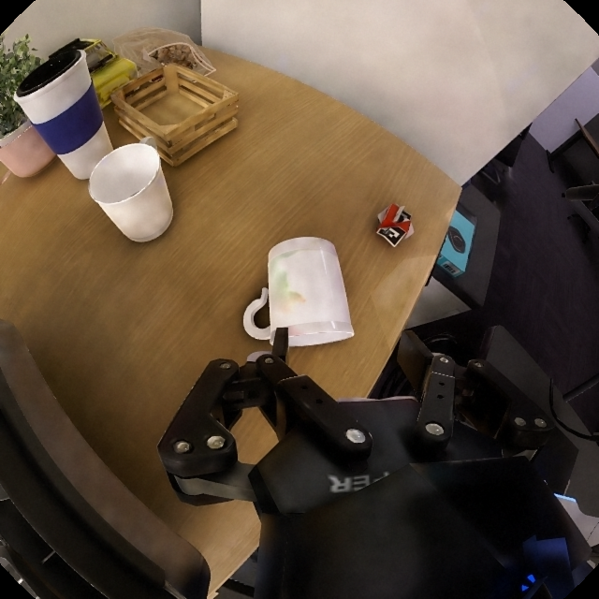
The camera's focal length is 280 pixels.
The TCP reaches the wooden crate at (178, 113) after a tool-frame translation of 20.3 centimetres left, 24.0 centimetres up and 22.4 centimetres forward.
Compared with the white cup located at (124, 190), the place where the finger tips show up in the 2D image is lower.
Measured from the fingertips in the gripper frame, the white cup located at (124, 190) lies 22.1 centimetres left, 11.6 centimetres up and 11.5 centimetres forward.
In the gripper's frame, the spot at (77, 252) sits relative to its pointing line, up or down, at 5.4 centimetres up.
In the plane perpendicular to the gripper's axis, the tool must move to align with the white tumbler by 25.6 centimetres left and 21.7 centimetres up.
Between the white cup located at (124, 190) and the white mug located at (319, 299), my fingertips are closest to the white mug.
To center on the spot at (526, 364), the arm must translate right.
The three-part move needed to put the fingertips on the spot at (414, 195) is 13.9 centimetres right, 11.1 centimetres up and 22.3 centimetres forward.
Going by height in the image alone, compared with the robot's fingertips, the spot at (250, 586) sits lower.
